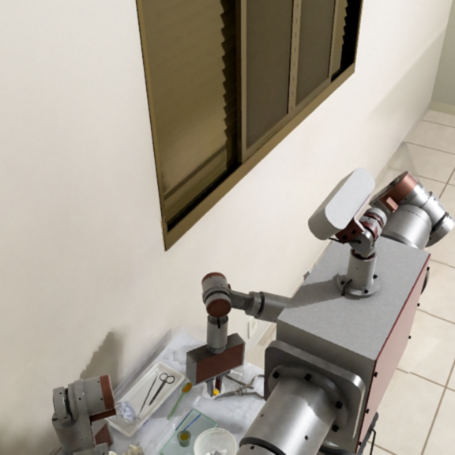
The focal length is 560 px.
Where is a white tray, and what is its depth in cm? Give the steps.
Location: (121, 424)
Opposite edges: (116, 428), (172, 367)
Apparent span = √((172 - 116)² + (428 - 367)²) = 83 px
Physical span ≈ 23.7 cm
Depth = focal length × physical span / apparent span = 560 × 23.7 / 83 = 159.9 cm
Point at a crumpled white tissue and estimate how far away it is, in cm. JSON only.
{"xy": [123, 408], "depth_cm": 152.7}
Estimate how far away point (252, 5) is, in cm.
168.5
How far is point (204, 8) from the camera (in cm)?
157.0
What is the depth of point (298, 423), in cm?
80.2
